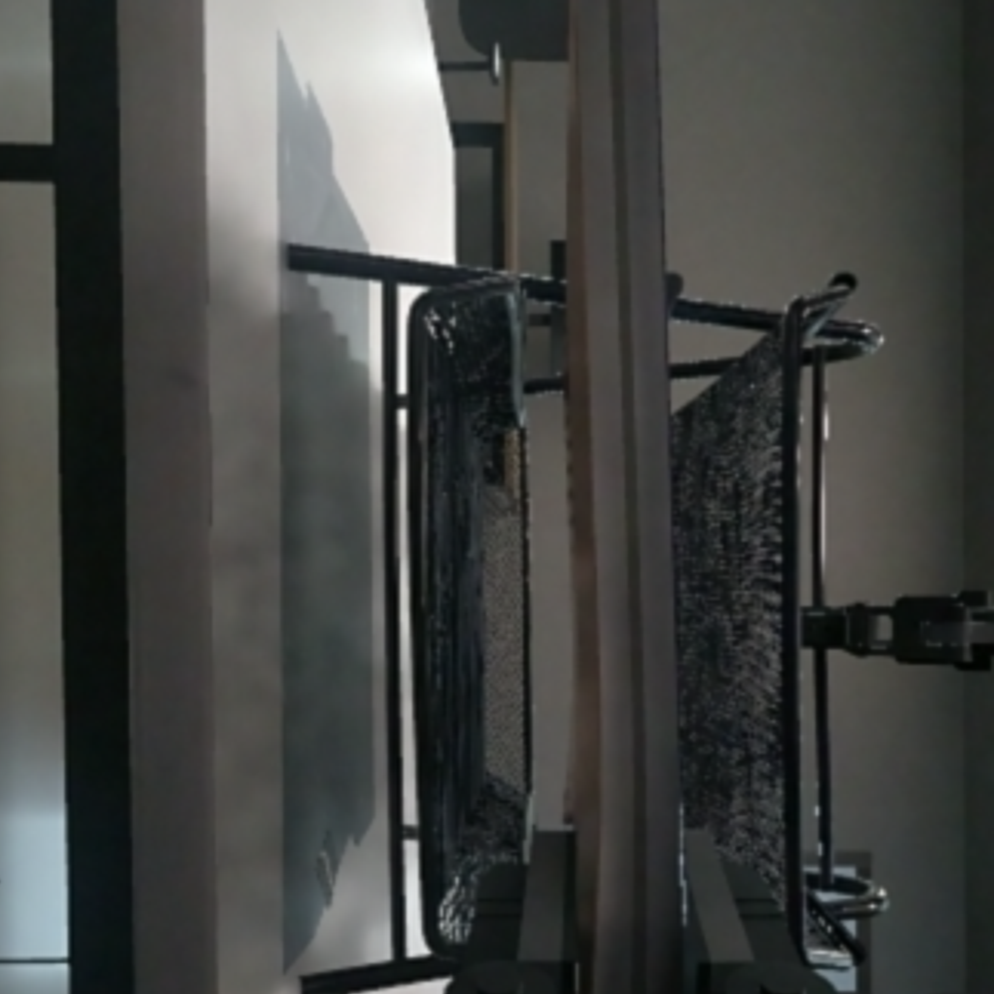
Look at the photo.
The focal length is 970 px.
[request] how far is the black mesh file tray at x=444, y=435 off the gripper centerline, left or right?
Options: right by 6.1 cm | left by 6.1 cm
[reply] left by 6.1 cm
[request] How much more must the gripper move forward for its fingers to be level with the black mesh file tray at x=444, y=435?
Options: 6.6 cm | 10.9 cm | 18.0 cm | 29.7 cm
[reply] 29.7 cm
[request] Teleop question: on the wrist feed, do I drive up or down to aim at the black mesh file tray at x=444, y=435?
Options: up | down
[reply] up
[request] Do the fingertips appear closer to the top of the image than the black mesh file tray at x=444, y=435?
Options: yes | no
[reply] no
